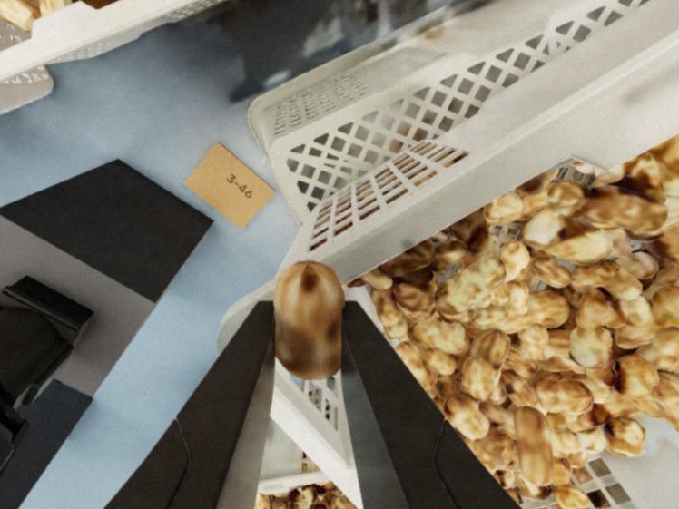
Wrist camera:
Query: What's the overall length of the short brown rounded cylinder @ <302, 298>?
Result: 2.8 cm
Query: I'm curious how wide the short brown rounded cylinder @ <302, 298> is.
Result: 1.6 cm
